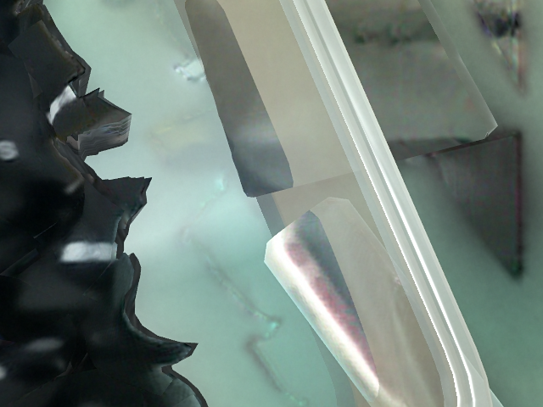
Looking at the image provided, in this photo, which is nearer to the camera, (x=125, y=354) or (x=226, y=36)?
(x=125, y=354)

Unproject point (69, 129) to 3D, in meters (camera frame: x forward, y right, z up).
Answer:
(0.272, -0.044, 0.016)

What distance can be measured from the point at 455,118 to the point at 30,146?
101mm

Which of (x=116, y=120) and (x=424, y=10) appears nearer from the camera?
(x=116, y=120)

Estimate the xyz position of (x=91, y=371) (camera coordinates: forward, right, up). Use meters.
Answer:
(0.265, -0.039, -0.036)

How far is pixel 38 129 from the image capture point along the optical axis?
279 mm

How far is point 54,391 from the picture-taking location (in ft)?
0.862

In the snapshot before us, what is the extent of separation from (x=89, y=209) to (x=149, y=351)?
36 millimetres

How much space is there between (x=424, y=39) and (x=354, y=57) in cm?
1.9

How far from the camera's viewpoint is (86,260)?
0.915ft

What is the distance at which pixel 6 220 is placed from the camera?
27.6 centimetres

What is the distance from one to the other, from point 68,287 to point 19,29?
0.195ft

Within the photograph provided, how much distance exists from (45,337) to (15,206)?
3.1 centimetres

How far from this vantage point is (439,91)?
300mm

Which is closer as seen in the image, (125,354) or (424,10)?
(125,354)

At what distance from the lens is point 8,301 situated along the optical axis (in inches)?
10.59

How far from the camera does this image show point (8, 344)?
268mm

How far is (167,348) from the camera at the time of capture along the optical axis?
27.1 centimetres

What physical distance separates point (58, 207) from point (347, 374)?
78 millimetres

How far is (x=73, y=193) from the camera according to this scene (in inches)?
11.08

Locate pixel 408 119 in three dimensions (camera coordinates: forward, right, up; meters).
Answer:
(0.296, 0.033, 0.020)
